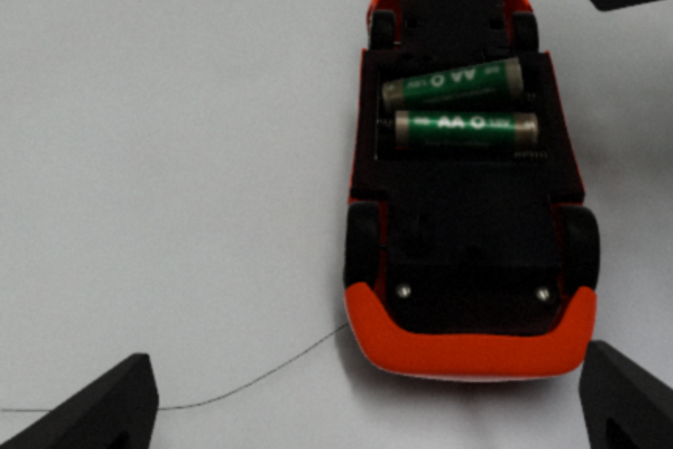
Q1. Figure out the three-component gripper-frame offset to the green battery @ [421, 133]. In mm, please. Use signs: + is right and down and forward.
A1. (17, -9, 100)

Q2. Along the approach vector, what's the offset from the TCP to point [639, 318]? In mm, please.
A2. 62

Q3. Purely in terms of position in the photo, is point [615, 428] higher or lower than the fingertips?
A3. lower

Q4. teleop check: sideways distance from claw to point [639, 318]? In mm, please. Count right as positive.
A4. 87

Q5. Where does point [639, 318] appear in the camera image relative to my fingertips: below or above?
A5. above

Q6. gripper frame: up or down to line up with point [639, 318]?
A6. down

